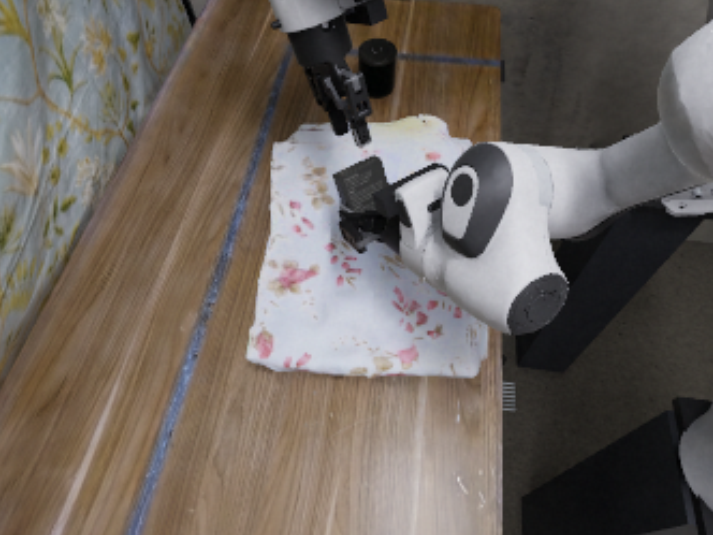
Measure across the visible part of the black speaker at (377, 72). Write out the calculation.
True size ≈ 12.1 cm
Edges: (377, 38), (377, 98)
Size in the image = 98 − 38 = 60 px
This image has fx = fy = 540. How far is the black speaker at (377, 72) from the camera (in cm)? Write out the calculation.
Distance = focal length × true size ÷ size in the image = 540 × 12.1 ÷ 60 = 108.9 cm
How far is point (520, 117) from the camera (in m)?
1.612
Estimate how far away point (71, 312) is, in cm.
87.8
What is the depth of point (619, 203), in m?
0.515
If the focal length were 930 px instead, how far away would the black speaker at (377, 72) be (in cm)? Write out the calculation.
Distance = focal length × true size ÷ size in the image = 930 × 12.1 ÷ 60 = 187.6 cm
